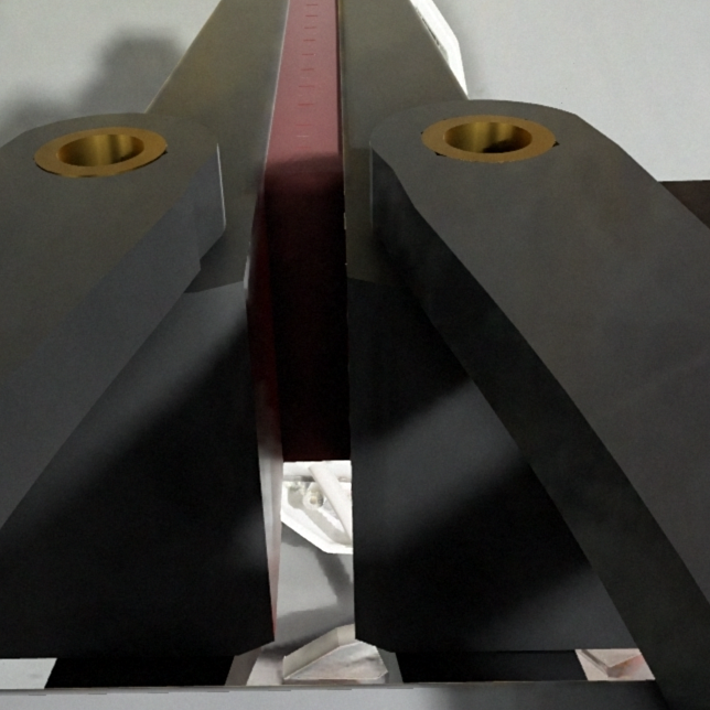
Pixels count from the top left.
Can you tell how far the surface at (227, 420) is from the camera (m)?
Around 0.046 m.

Depth of the surface at (314, 42) from the viewer (m)?
Around 0.080 m.

I'd like the distance from the camera to the surface at (502, 8). Measure in m.
Around 0.188 m.

How far does the surface at (354, 555) lie from the point of view of this shot (m)?
Around 0.052 m.

Which is nearer to the camera, would you say: the surface at (71, 128) or the surface at (8, 131)?
The surface at (71, 128).

need distance the surface at (8, 131) to the surface at (227, 420)
Measure in m.
Around 0.164 m.

How far into the scene is the surface at (456, 601), counting from the camera (m)?
Around 0.053 m.

